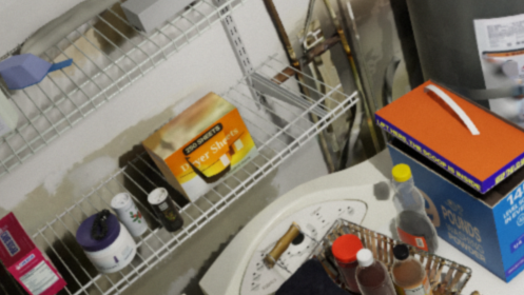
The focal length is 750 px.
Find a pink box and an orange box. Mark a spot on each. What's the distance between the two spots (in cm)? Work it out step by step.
Pink box: pixel (18, 239), depth: about 146.7 cm
Orange box: pixel (212, 130), depth: about 150.0 cm
Difference in the image plane: about 43.3 cm
Depth difference = 150.0 - 146.7 = 3.3 cm
Distance = sqrt(difference in the image plane^2 + depth difference^2) = sqrt(43.3^2 + 3.3^2) = 43.4 cm
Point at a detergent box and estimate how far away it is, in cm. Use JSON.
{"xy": [507, 190], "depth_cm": 161.9}
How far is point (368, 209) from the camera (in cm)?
172.6
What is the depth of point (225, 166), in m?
1.53
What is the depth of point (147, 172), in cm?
181.1
